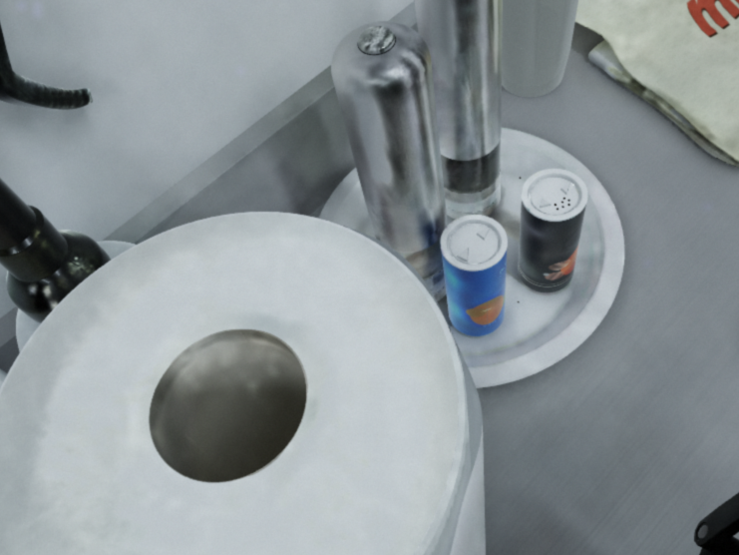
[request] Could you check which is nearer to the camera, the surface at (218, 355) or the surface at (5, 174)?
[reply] The surface at (218, 355).
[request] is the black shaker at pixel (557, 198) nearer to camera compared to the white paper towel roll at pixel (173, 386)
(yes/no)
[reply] No.
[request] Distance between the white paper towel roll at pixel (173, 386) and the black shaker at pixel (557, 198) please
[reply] 29.8 cm.
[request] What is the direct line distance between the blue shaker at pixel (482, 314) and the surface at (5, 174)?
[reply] 29.2 cm.
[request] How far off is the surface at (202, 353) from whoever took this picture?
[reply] 19.1 cm.
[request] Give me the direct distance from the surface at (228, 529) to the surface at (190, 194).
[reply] 33.2 cm.
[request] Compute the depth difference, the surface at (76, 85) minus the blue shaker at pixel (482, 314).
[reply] -7.2 cm.
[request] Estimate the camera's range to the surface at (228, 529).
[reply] 15.8 cm.
